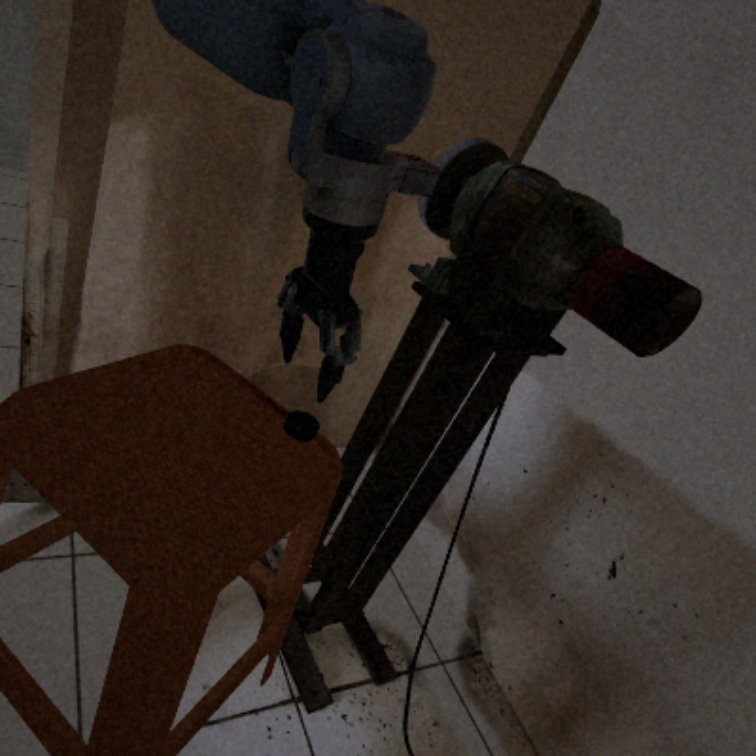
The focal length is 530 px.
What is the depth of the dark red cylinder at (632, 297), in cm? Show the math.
True span: about 11.3 cm
Opposite edges: (587, 265), (682, 333)
Apparent span = sqrt((682 - 587)^2 + (333 - 265)^2) = 117 px
Depth = focal length * true span / apparent span = 530 * 11.3 / 117 = 51.2 cm
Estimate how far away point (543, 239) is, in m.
0.569
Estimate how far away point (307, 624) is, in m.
0.953
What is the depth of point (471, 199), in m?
0.652
